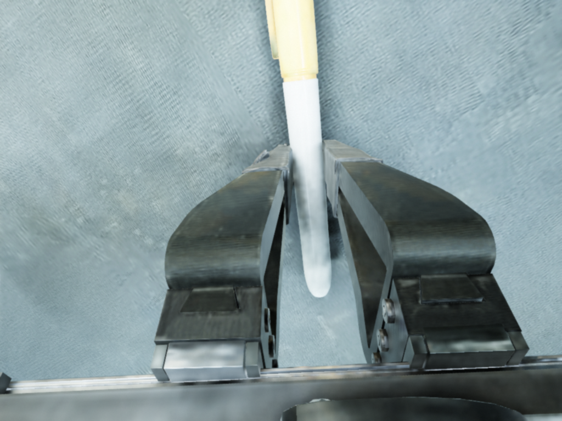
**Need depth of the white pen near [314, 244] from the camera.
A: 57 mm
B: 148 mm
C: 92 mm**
B

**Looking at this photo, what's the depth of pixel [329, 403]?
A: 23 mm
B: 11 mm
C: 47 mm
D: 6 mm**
C

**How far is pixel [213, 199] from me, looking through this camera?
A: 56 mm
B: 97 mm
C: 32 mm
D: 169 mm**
B

